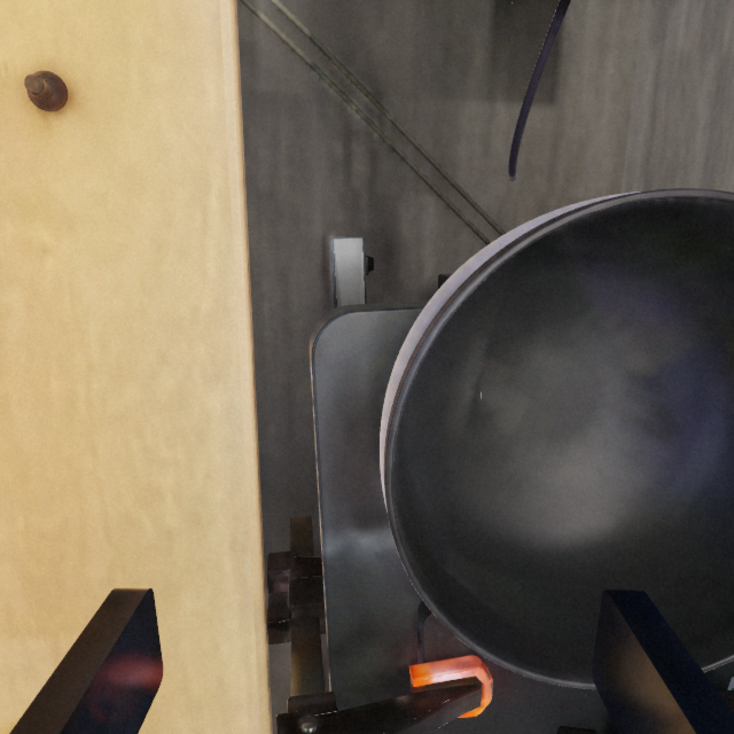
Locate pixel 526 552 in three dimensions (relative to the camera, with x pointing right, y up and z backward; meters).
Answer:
(0.073, -0.085, -0.256)

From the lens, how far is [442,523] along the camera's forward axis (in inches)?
9.56

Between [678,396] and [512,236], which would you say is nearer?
[512,236]

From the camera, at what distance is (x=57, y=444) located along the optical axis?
26.5cm

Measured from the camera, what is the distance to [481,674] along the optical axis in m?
0.27

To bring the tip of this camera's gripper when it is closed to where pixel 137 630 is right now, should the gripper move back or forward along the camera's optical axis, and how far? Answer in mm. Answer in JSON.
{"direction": "back", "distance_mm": 22}

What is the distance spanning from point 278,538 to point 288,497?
0.09 m

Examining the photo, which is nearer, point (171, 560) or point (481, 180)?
point (171, 560)

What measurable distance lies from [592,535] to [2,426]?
0.914 feet

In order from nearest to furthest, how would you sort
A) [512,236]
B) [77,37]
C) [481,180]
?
[512,236] < [77,37] < [481,180]

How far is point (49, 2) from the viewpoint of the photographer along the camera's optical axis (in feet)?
0.73

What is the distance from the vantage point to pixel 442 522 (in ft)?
0.80

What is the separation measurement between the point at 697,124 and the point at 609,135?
174 millimetres

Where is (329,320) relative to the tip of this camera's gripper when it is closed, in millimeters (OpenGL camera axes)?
(-18, 67, -117)

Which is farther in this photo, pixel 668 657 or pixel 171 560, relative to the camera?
pixel 171 560

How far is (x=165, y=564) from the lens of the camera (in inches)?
11.38

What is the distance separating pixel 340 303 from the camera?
0.93m

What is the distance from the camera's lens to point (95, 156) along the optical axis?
237 mm

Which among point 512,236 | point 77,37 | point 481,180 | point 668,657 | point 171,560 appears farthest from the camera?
point 481,180

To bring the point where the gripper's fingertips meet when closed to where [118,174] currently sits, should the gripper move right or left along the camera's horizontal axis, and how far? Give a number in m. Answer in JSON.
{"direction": "left", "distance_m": 0.109}

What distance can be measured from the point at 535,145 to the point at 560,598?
927 millimetres

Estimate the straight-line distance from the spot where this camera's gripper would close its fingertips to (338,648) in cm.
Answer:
18.3

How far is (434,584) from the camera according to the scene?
0.20 metres

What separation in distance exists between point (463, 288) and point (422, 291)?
0.88m

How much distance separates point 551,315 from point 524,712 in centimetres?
20.5

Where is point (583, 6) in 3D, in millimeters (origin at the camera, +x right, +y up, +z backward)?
(367, 612, -949)

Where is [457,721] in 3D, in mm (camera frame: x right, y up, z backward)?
(46, -180, -284)
